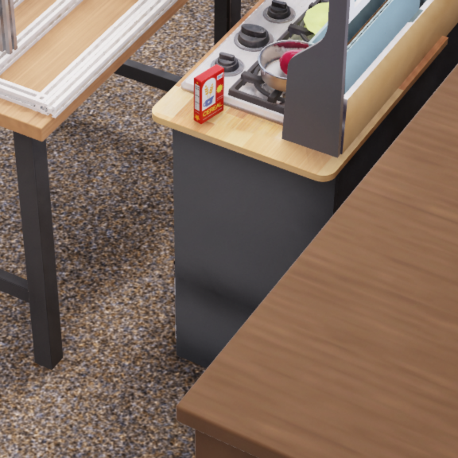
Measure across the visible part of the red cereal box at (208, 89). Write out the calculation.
Real size ≈ 7.8 cm
Endpoints: (208, 120), (209, 68)
Size in the image = √((209 - 208)² + (120 - 68)²) = 52 px
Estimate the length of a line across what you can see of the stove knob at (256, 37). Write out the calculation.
Real size ≈ 4.6 cm
Endpoints: (239, 31), (268, 41)
Size in the image = √((268 - 239)² + (41 - 31)²) = 31 px
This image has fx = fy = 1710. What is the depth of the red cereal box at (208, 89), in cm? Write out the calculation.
Distance = focal length × real size / size in the image = 1710 × 7.8 / 52 = 256.5 cm
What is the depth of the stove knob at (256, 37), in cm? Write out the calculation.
Distance = focal length × real size / size in the image = 1710 × 4.6 / 31 = 253.7 cm
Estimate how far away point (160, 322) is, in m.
2.90
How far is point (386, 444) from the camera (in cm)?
178.2
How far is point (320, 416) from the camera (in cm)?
181.7
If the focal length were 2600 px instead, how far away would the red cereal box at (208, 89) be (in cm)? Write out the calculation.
Distance = focal length × real size / size in the image = 2600 × 7.8 / 52 = 390.0 cm
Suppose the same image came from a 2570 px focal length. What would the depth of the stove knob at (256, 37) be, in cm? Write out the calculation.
Distance = focal length × real size / size in the image = 2570 × 4.6 / 31 = 381.4 cm
